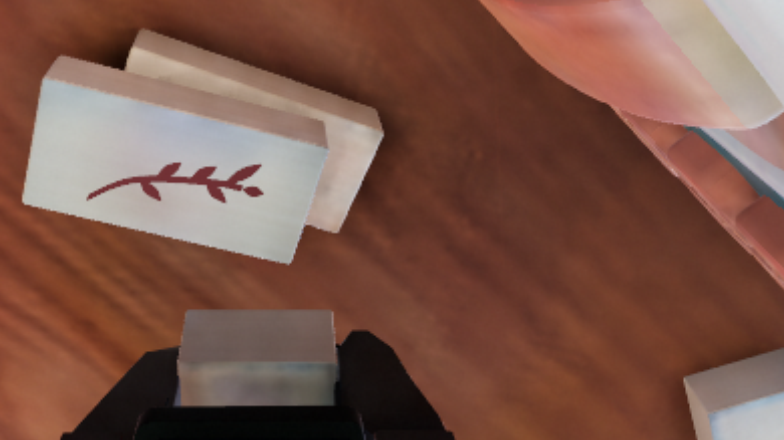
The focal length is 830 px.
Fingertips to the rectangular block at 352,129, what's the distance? 59 mm
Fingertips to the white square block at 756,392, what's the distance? 149 mm
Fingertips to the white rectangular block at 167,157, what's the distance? 49 mm
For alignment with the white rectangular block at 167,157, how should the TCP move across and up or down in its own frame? left 20 mm; up 40 mm
